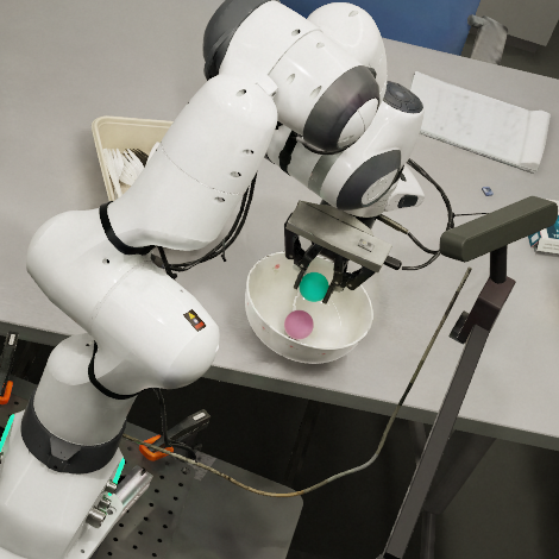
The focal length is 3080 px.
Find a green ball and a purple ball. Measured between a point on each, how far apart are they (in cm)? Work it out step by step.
Green ball: at (319, 283), depth ≈ 408.4 cm
Purple ball: at (293, 325), depth ≈ 410.1 cm
Offset in the image plane ≈ 6.6 cm
Depth offset = 410.1 − 408.4 = 1.7 cm
Total distance = √(offset in the image plane² + depth offset²) = √(6.6² + 1.7²) = 6.8 cm
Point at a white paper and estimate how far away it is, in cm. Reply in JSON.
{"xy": [520, 131], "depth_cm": 460.2}
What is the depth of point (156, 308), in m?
3.46
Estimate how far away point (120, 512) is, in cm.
374.3
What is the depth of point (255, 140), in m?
3.40
